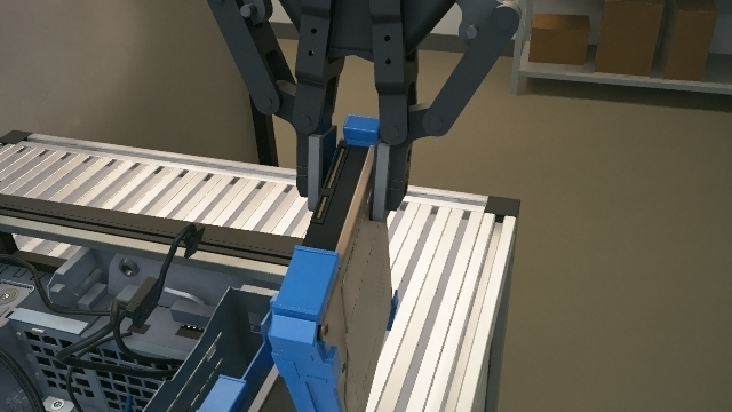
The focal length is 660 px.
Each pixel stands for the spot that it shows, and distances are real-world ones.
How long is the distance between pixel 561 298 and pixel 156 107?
123.6cm

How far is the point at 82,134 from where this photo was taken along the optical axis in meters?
1.509

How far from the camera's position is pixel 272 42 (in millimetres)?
298

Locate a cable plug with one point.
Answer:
[193, 243]

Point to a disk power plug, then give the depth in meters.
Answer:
(135, 309), 0.367 meters

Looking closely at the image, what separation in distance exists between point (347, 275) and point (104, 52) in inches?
57.19

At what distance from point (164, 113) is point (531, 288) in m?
1.145

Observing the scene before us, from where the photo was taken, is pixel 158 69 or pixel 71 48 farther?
pixel 158 69

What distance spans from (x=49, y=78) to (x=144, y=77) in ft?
1.070

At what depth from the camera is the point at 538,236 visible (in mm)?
2123

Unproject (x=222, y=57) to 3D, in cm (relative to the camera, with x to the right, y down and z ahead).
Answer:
(-44.5, -45.9, 205.0)

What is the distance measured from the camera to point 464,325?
66.0 cm

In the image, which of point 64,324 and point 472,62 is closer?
point 472,62

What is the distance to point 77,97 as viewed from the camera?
1475 mm

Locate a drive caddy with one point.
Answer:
(345, 324)

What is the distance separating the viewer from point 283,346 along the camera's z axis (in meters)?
0.251

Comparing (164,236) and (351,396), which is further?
(164,236)

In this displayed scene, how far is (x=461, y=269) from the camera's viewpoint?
0.730 metres

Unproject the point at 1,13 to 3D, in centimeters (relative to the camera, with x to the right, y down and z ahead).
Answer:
(-69.0, -36.5, 125.2)

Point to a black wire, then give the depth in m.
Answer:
(149, 359), 0.456 m

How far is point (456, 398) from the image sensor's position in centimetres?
59.8
